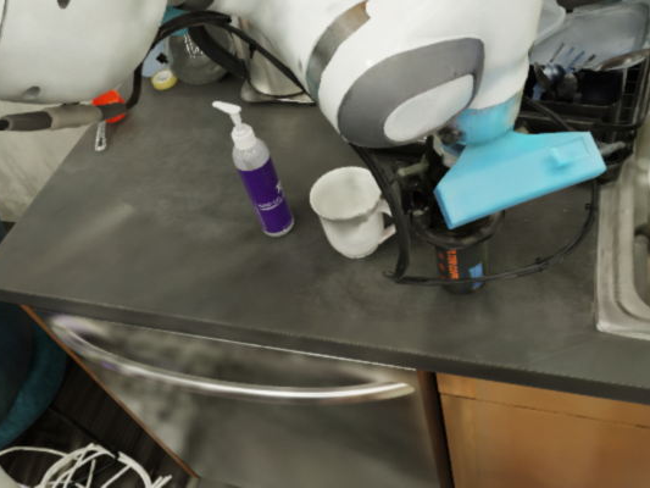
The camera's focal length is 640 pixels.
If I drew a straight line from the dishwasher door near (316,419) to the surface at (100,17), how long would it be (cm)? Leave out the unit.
80.3
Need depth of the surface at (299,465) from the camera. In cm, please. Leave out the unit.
119.4
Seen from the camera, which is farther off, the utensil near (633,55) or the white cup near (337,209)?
white cup
